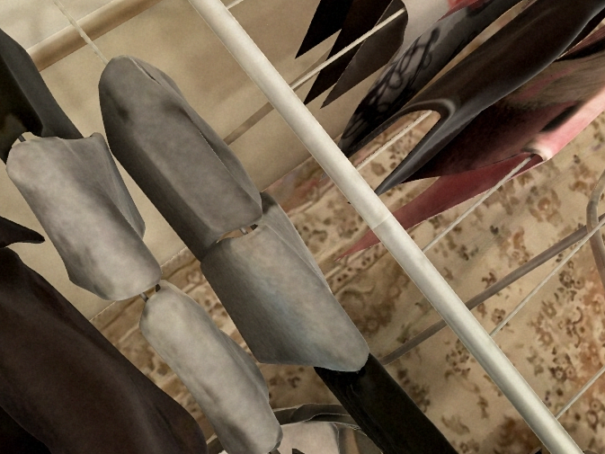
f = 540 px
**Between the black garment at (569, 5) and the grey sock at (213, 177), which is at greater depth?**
The black garment.

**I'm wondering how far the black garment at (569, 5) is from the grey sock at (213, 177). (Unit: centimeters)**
27.5 centimetres.

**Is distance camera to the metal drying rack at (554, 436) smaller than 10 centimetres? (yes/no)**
No.

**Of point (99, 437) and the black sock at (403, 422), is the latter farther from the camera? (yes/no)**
Yes.

